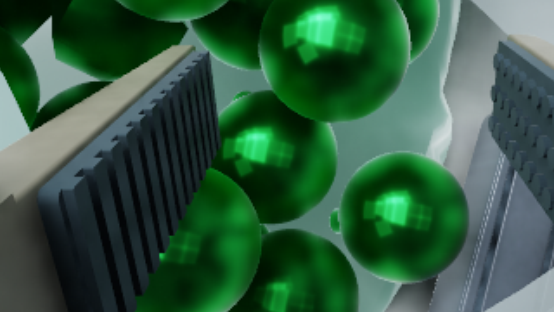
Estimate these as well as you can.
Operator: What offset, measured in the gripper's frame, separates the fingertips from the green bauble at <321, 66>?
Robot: 0.6 centimetres left, 0.1 centimetres up and 1.4 centimetres forward to get there.
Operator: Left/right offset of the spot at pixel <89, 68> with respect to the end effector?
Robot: 7.2 centimetres left, roughly.
